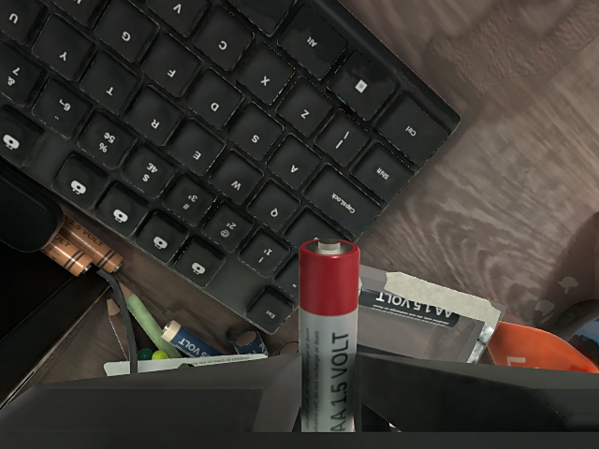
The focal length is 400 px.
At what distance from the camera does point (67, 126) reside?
0.492 ft

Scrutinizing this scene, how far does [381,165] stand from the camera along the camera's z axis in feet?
0.52

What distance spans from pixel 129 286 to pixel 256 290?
72mm

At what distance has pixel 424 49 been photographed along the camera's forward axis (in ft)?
0.52

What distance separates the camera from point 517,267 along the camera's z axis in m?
0.19

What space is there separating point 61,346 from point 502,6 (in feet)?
0.87

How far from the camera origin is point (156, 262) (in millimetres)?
198

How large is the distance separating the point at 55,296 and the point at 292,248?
101 millimetres

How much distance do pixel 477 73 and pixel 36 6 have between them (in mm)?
165

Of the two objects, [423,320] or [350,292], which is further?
[423,320]

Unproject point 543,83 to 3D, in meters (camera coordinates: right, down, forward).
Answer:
(0.100, -0.058, 0.163)

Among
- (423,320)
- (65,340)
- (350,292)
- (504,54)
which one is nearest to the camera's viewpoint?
(350,292)

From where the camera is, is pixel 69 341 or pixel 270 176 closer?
pixel 270 176

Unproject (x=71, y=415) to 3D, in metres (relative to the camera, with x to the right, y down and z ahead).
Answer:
(-0.014, 0.012, 0.025)

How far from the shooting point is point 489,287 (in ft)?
0.65

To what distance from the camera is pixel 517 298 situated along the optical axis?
200mm

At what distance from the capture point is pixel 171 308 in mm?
207
